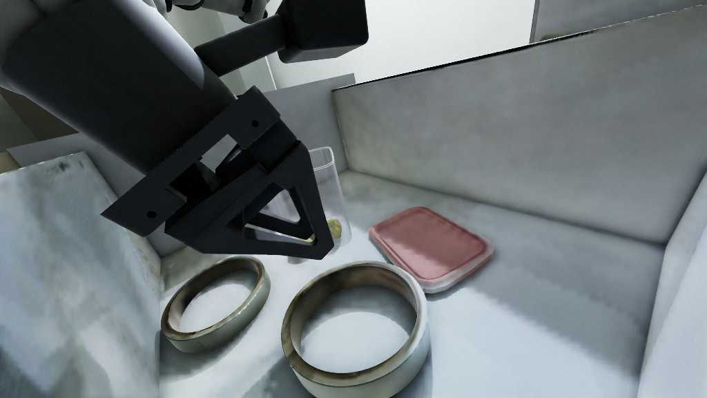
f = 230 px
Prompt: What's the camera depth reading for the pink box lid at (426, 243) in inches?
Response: 8.5

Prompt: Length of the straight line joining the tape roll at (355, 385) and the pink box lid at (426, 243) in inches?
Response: 5.3

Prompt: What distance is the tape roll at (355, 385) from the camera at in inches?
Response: 4.4

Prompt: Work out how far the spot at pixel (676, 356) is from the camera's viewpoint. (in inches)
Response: 3.1

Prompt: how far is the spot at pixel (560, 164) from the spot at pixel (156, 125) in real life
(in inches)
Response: 10.8

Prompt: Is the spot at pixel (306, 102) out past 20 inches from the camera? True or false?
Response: False.

